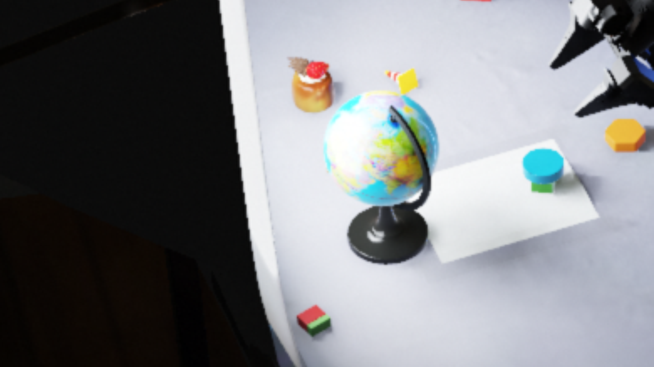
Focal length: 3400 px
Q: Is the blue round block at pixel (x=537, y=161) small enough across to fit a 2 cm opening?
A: no
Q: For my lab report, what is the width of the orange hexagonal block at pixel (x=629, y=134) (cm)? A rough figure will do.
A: 5 cm
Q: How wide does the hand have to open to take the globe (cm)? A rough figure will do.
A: 12 cm
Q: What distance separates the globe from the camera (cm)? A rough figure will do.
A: 401 cm
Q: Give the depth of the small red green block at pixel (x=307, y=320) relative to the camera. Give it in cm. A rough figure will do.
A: 405 cm
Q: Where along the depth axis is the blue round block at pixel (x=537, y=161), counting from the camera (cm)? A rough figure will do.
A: 419 cm
